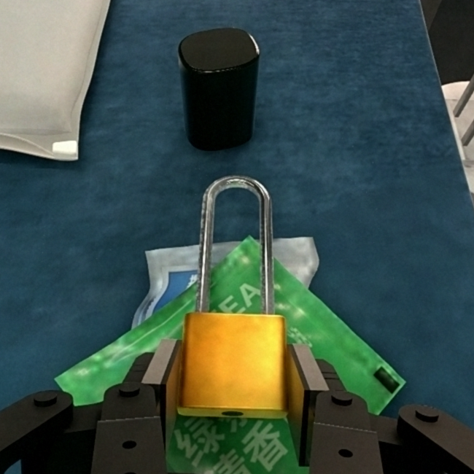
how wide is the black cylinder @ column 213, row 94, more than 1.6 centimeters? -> Yes.
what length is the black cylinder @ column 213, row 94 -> About 5.7 centimeters.
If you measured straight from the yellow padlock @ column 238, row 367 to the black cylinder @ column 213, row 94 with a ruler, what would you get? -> Best guess: 13.1 centimeters.
